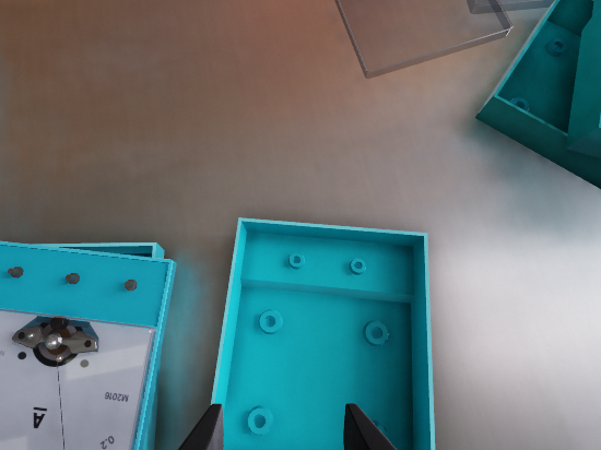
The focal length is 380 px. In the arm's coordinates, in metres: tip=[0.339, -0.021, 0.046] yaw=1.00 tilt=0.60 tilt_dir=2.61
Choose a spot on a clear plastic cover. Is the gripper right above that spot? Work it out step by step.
Clear plastic cover: pixel (401, 26)
Spot straight below the gripper: (283, 381)
Offset right in the image ≈ 0.078 m
Offset up in the image ≈ 0.209 m
Image right, in the arm's axes = (cos(yaw), sin(yaw)) = (cos(1.00), sin(1.00)) = (0.540, 0.841)
Image up, in the arm's axes = (-sin(yaw), cos(yaw)) = (-0.841, 0.540)
Move = offset right · image right + offset up · image up = 0.078 · (0.540, 0.841) + 0.209 · (-0.841, 0.540) = (-0.134, 0.178) m
New position = tip + move = (0.339, -0.021) + (-0.134, 0.178) = (0.205, 0.157) m
Distance to move = √((-0.134)² + 0.178²) = 0.223 m
Lined up (within 0.02 m)? 0.223 ≥ 0.02, so no
